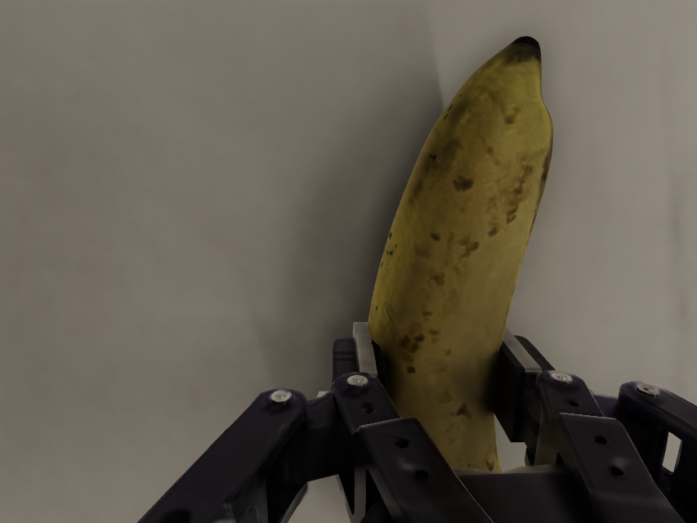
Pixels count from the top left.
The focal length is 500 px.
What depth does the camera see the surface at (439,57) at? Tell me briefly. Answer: Somewhere near 16 cm.
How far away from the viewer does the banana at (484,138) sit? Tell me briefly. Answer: 12 cm or so.
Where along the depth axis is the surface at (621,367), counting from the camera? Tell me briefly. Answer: 20 cm.
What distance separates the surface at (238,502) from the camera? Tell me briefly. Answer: 9 cm or so.
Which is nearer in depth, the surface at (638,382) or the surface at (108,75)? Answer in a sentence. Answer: The surface at (638,382) is closer.
